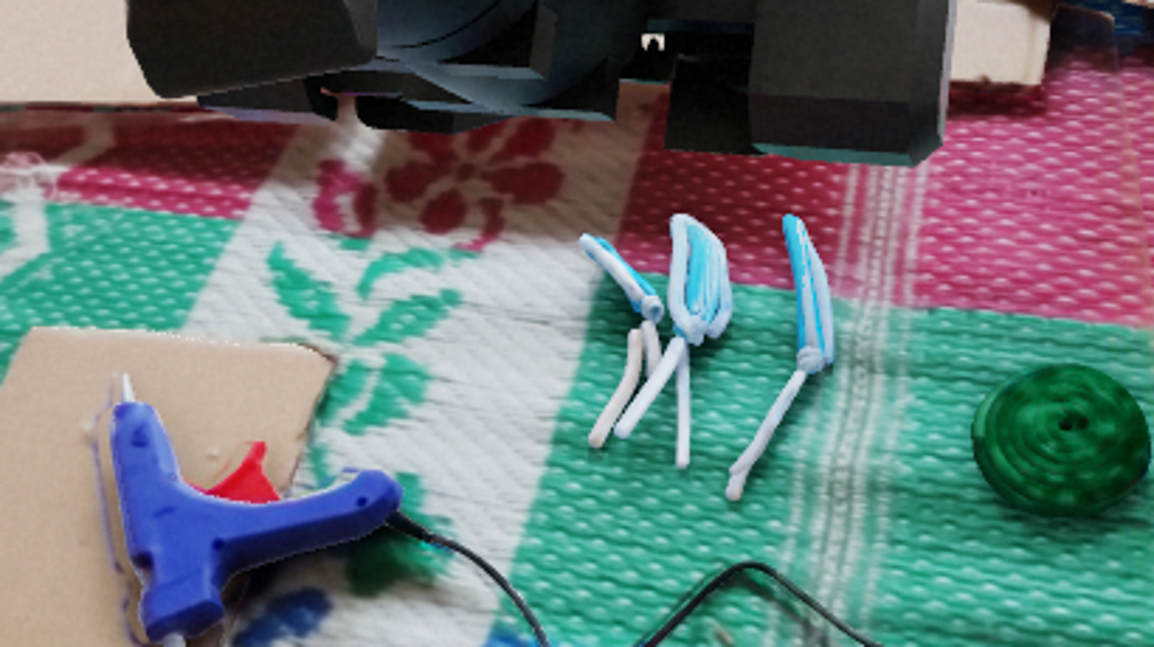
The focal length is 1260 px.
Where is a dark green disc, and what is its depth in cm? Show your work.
Position in the image: (1020, 434)
Opposite edges: (971, 438), (1150, 438)
Size in pixels = 1150 − 971 = 179 px
Actual size ≈ 6.7 cm
Distance = focal length × actual size / size in pixels = 1260 × 6.7 / 179 = 47.2 cm
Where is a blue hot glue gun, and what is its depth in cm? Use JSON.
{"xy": [181, 555], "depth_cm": 50.0}
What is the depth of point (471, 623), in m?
0.494
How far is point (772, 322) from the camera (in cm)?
56.2
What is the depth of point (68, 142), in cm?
71.7
